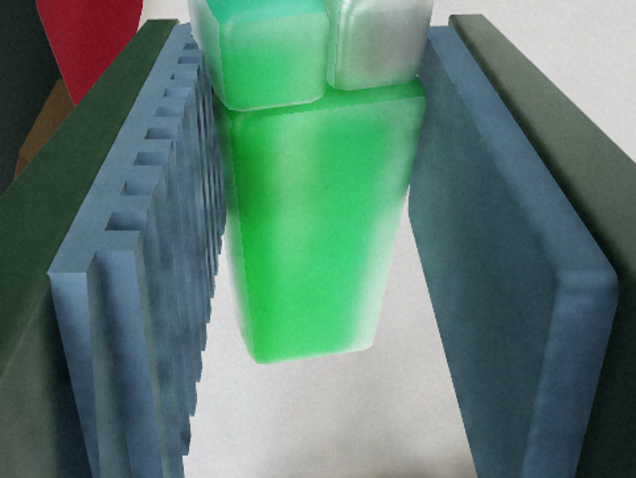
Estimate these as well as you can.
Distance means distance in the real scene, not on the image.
Kindly provide the distance between the spot at pixel <269, 302> and the spot at pixel <241, 352>. Reply in plain English.

The spot at pixel <269, 302> and the spot at pixel <241, 352> are 255 millimetres apart.

What depth would a depth sensor at the camera report for the spot at pixel <109, 122>? Reply in plain English.

The camera is separated from the spot at pixel <109, 122> by 52 millimetres.

distance from camera to the green lighter at <357, 37>? Reply in plain English.

The z-distance from the camera to the green lighter at <357, 37> is 64 millimetres.

what is distance of the spot at pixel <222, 133> to the camera
Reply in plain English.

The range from the camera to the spot at pixel <222, 133> is 73 millimetres.

